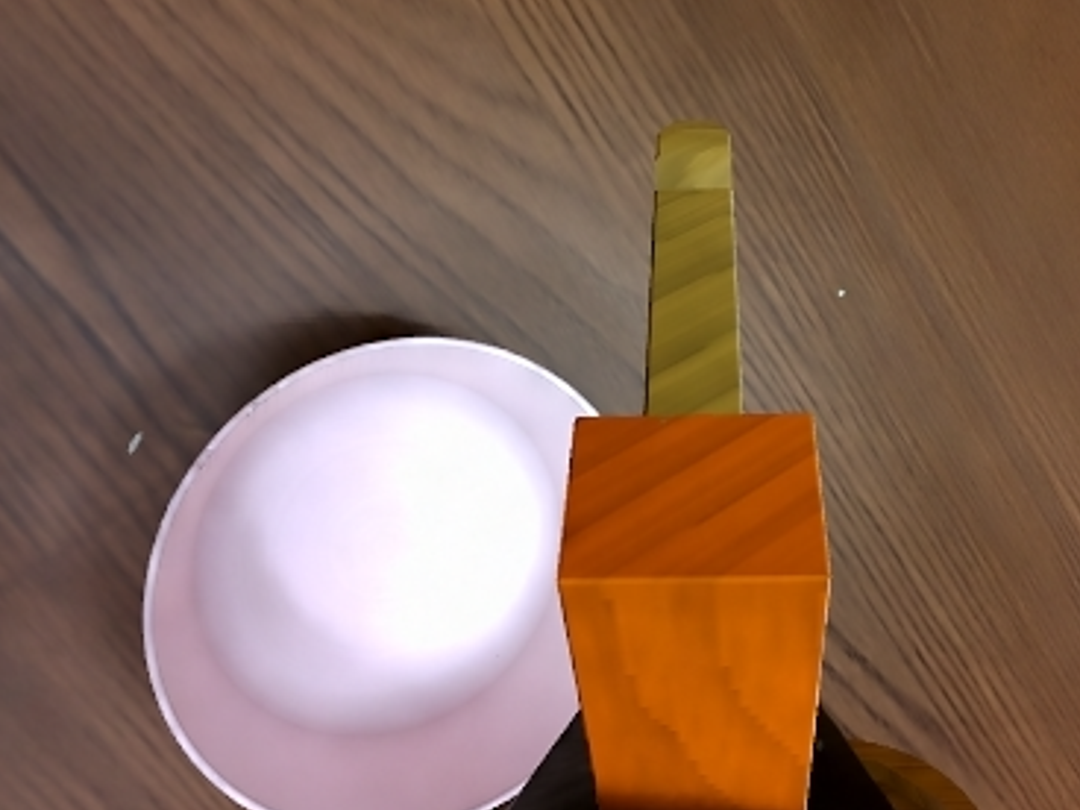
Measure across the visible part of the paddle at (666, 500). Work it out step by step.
Physical size ≈ 1.2 cm
Edge pixels: (564, 500), (821, 500)
Size in the image = 821 − 564 = 257 px
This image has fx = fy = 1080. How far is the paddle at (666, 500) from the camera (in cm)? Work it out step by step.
Distance from the camera = focal length × physical size ÷ size in the image = 1080 × 1.2 ÷ 257 = 5.0 cm
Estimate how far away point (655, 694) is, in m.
0.05
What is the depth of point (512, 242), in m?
0.32
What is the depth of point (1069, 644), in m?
0.42
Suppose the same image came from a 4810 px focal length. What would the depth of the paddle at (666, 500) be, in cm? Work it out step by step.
Distance from the camera = focal length × physical size ÷ size in the image = 4810 × 1.2 ÷ 257 = 22.5 cm
